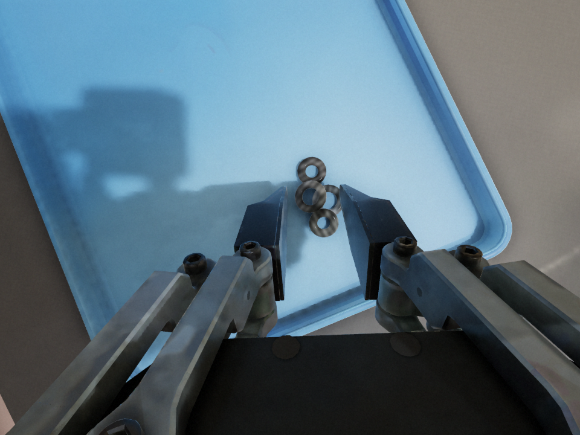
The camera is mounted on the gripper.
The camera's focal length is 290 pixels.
<question>So which is further, the spot at pixel (x=165, y=255) or the spot at pixel (x=251, y=296)?</question>
<answer>The spot at pixel (x=165, y=255).</answer>
<question>Depth of the metal ring located at (x=300, y=170) from the viewer?</question>
<answer>Roughly 5.8 in.</answer>
<question>please estimate depth for the spot at pixel (x=170, y=214)</question>
<answer>Roughly 6.0 in.</answer>
<question>How far away does the spot at pixel (x=451, y=43) sit from the point where this was shot?</question>
<answer>Roughly 5.9 in.</answer>
